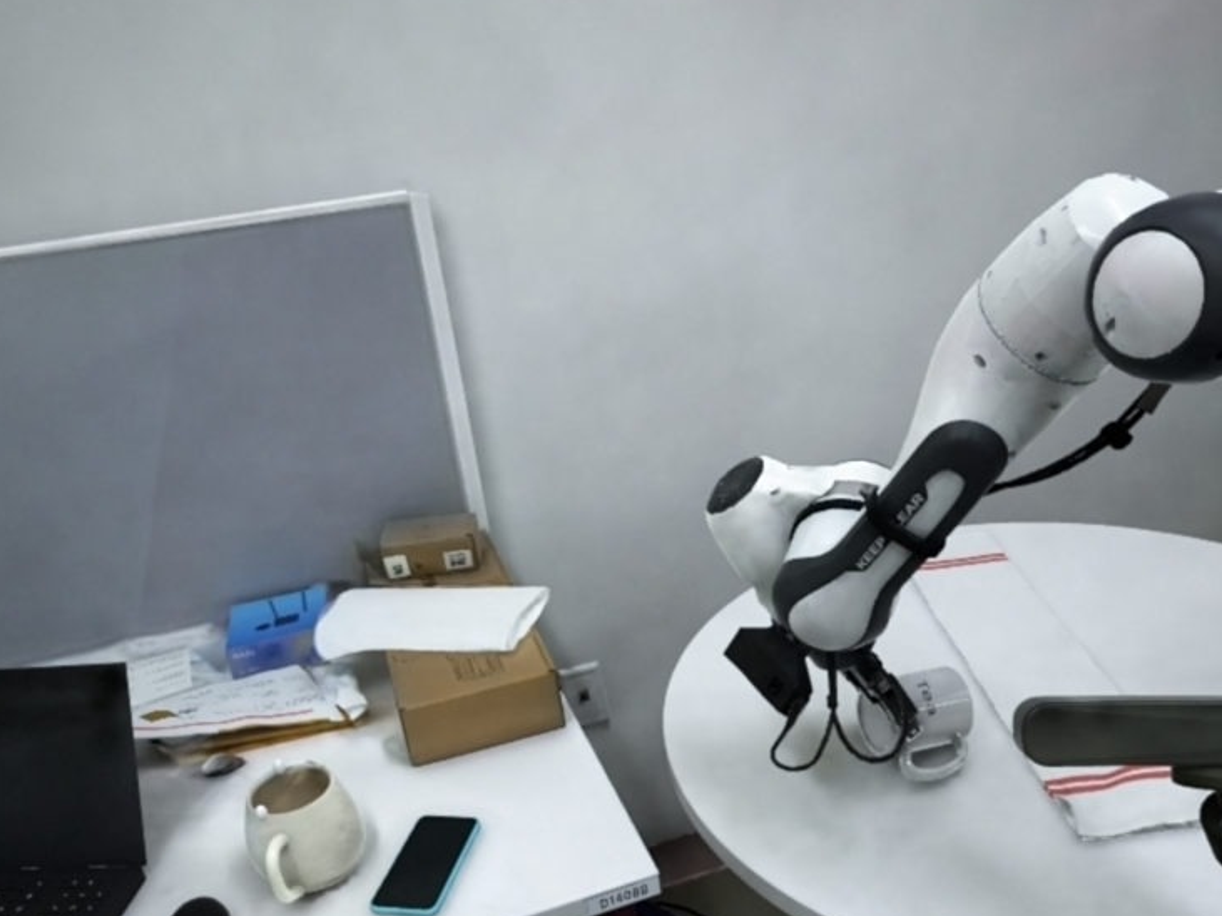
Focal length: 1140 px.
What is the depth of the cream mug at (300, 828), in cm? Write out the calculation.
True size ≈ 13.2 cm
Opposite edges: (261, 775), (339, 880)
Apparent size = √((339 − 261)² + (880 − 775)²) = 131 px
Depth = focal length × true size / apparent size = 1140 × 13.2 / 131 = 114.9 cm
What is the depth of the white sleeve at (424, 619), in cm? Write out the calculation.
True size ≈ 28.6 cm
Opposite edges: (314, 626), (539, 613)
Apparent size = √((539 − 314)² + (626 − 613)²) = 225 px
Depth = focal length × true size / apparent size = 1140 × 28.6 / 225 = 144.9 cm
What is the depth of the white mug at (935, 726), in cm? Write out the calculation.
True size ≈ 11.8 cm
Opposite edges: (932, 668), (938, 778)
Apparent size = √((938 − 932)² + (778 − 668)²) = 110 px
Depth = focal length × true size / apparent size = 1140 × 11.8 / 110 = 122.3 cm
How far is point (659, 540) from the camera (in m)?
1.852
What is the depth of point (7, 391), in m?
1.401
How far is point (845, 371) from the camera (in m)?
1.832
